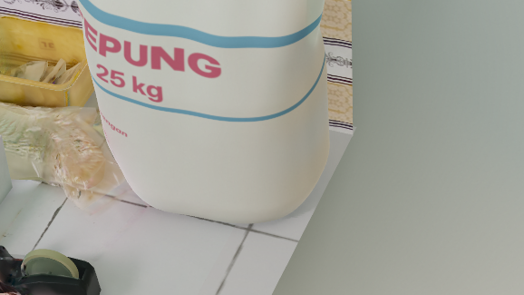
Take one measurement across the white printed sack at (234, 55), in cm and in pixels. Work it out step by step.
Real span: about 35.4 cm
Opposite edges: (87, 59), (325, 53)
Span in pixels = sqrt((325 - 87)^2 + (59 - 53)^2) = 238 px
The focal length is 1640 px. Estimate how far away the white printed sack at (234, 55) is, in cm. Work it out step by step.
Distance = focal length * real span / span in pixels = 1640 * 35.4 / 238 = 243.9 cm
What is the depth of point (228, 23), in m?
2.318
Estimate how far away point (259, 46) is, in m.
2.321
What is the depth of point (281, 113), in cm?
239.2
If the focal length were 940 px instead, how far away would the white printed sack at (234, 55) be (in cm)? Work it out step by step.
Distance = focal length * real span / span in pixels = 940 * 35.4 / 238 = 139.8 cm
